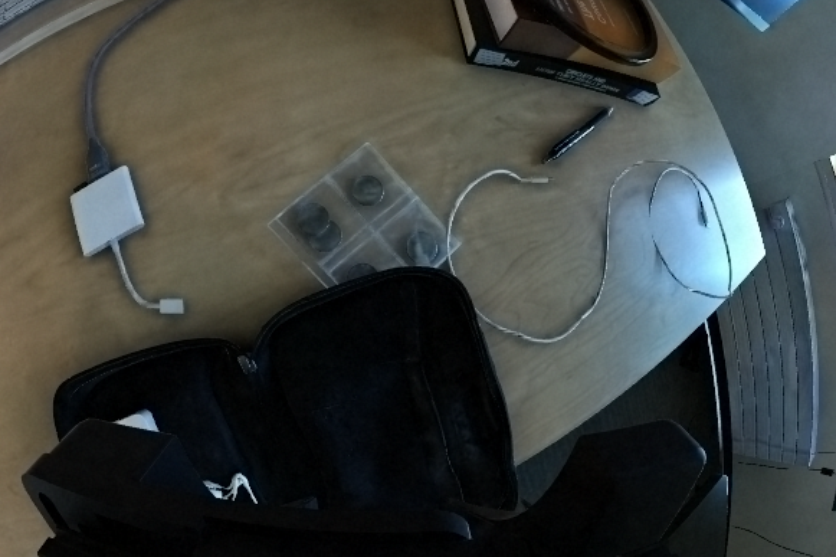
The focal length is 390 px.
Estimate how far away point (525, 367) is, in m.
0.296
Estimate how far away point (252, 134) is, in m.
0.278
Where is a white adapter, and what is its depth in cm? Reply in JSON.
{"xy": [107, 213], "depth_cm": 24.0}
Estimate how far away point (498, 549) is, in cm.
6.9
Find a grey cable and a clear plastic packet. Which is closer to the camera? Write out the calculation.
Grey cable: pixel (100, 166), depth ≈ 24.2 cm
Clear plastic packet: pixel (384, 235), depth ≈ 28.3 cm
Comparison: 24.2 < 28.3
Closer to the camera: grey cable
